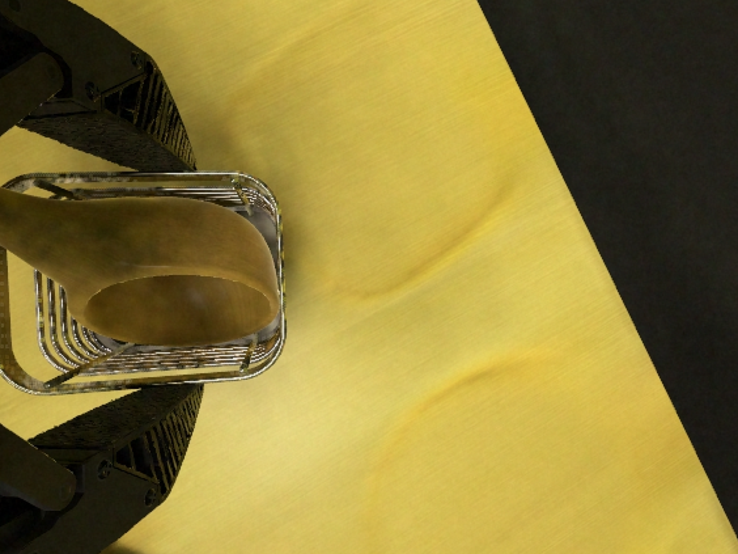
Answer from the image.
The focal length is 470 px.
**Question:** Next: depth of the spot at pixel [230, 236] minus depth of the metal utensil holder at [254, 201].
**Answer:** Approximately -3.0 centimetres

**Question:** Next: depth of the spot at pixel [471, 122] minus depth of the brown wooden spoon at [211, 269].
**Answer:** Approximately 14.0 centimetres

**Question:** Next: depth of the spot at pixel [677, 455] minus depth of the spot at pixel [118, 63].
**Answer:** Approximately 21.8 centimetres

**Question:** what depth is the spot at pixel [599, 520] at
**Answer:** Approximately 33.3 centimetres

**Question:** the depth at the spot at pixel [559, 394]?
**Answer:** Approximately 32.8 centimetres

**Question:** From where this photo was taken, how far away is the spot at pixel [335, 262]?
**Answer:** Approximately 30.0 centimetres

